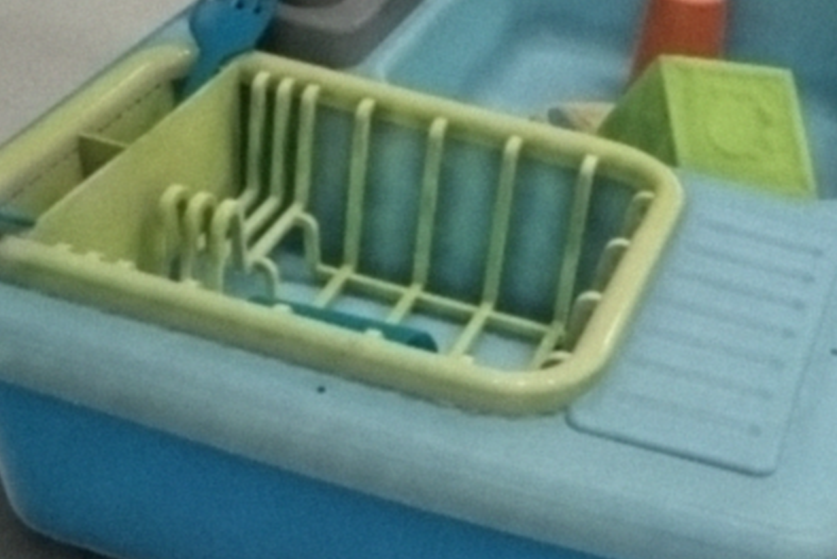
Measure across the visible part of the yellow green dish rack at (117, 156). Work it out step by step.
Physical size ≈ 18.3 cm
Edge pixels: (17, 137), (641, 302)
Size in pixels = √((641 - 17)² + (302 - 137)²) = 645 px
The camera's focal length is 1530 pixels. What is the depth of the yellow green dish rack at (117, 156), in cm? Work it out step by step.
Distance = focal length × physical size / size in pixels = 1530 × 18.3 / 645 = 43.4 cm
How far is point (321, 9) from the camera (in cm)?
51.5
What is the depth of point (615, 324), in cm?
39.9
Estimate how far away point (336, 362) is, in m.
0.38
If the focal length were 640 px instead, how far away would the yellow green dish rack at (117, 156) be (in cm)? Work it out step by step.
Distance = focal length × physical size / size in pixels = 640 × 18.3 / 645 = 18.2 cm
